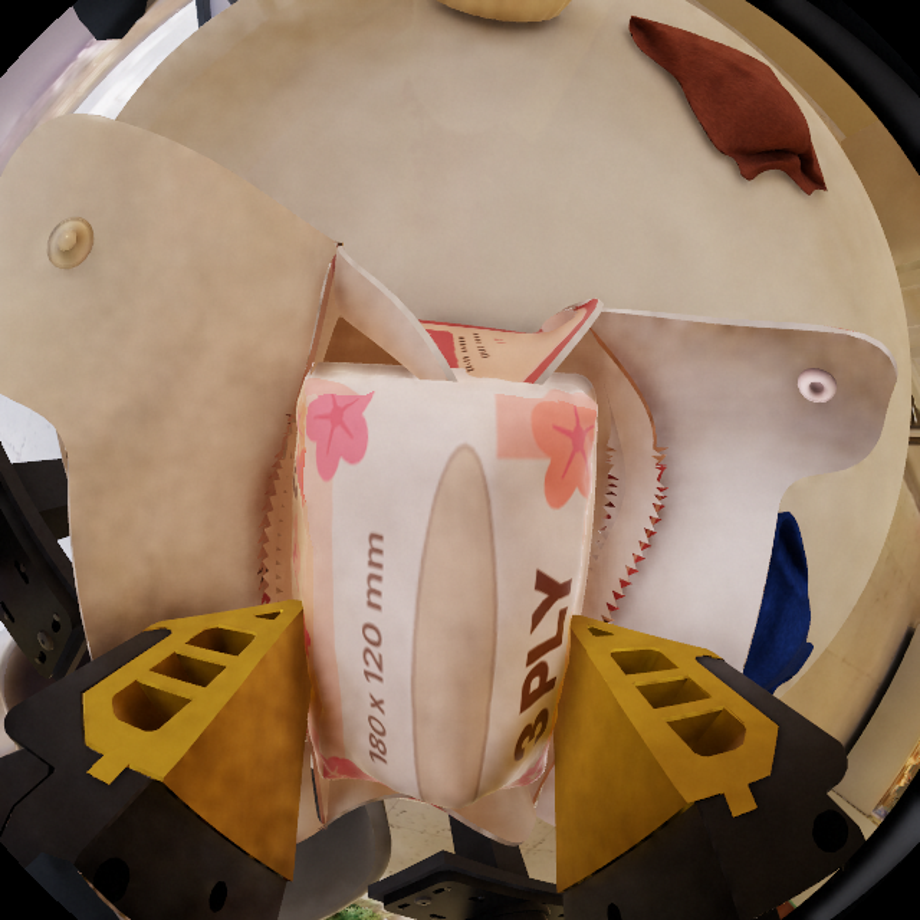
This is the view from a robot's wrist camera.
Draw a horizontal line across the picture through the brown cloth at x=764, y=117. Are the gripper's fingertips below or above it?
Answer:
Below.
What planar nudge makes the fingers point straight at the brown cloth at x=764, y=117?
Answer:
Right by 0.21 metres and up by 0.22 metres.
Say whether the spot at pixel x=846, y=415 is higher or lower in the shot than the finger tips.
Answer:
Higher.
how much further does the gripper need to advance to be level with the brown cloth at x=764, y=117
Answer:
0.16 metres.
